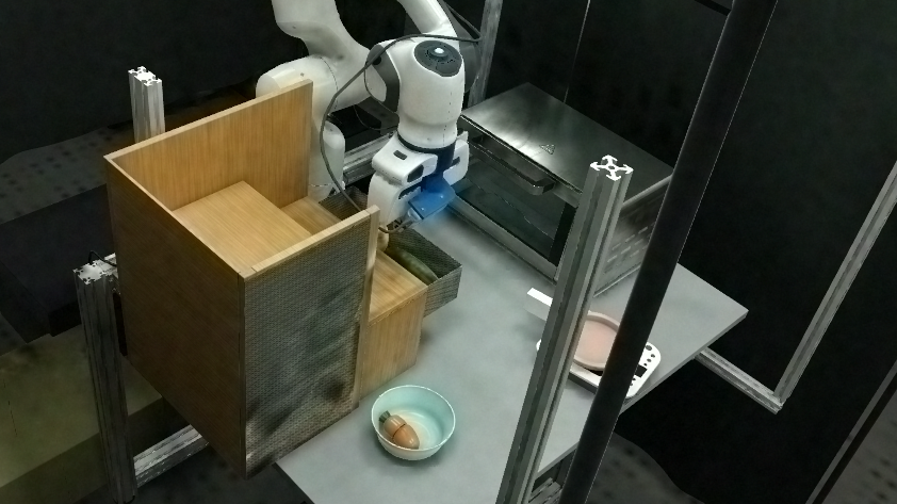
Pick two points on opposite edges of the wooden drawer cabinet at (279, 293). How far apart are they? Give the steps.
True span ≈ 50.3 cm
Opposite edges: (152, 137), (364, 397)
Span in pixels = √((364 - 152)² + (397 - 137)²) = 335 px
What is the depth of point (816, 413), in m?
2.118
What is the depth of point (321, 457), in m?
1.460
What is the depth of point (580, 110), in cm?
228.1
